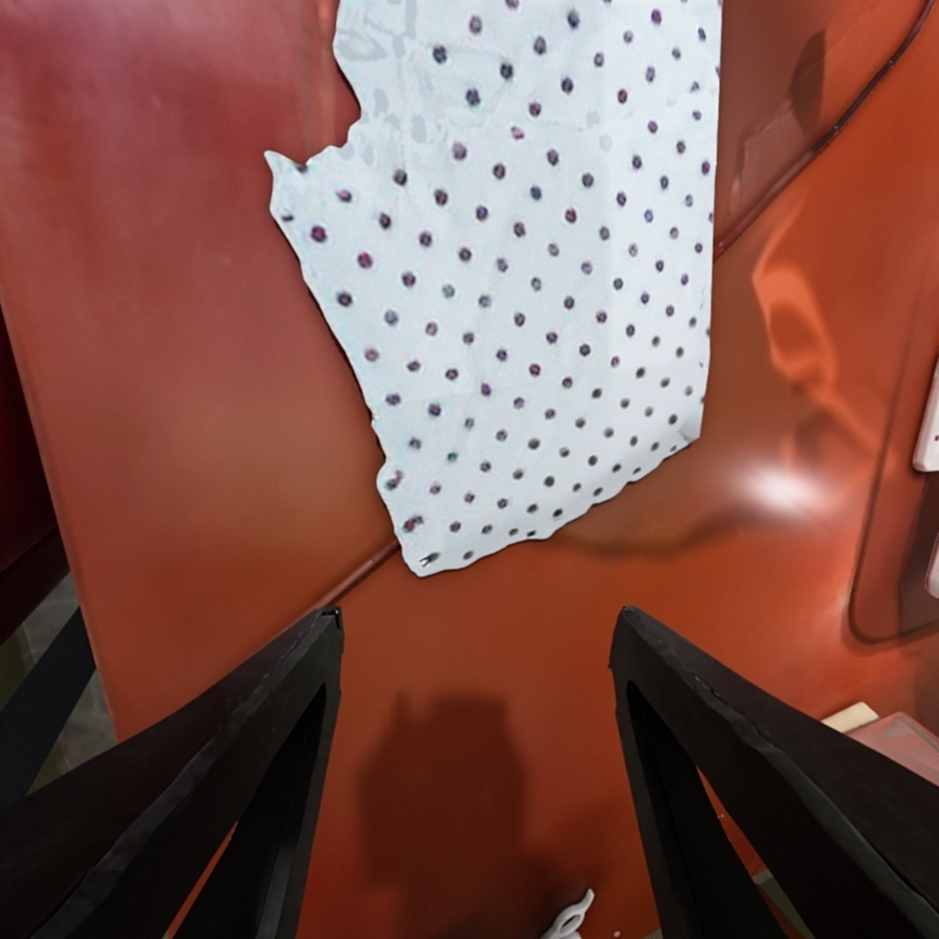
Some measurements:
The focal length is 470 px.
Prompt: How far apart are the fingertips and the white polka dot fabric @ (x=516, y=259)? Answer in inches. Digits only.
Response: 8.0

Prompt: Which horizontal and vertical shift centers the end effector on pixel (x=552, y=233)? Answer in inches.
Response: 1.7 right and 2.9 up

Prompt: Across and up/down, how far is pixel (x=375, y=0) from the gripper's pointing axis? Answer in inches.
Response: 1.6 left and 6.3 up

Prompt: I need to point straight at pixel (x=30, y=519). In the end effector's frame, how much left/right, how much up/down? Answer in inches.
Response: 8.9 left and 2.3 down

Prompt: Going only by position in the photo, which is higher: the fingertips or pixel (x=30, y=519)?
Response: pixel (x=30, y=519)

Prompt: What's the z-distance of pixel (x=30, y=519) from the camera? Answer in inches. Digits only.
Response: 9.5

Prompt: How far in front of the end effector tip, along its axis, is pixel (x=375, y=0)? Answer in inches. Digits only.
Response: 7.7

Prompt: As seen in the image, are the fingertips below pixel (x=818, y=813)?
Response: no

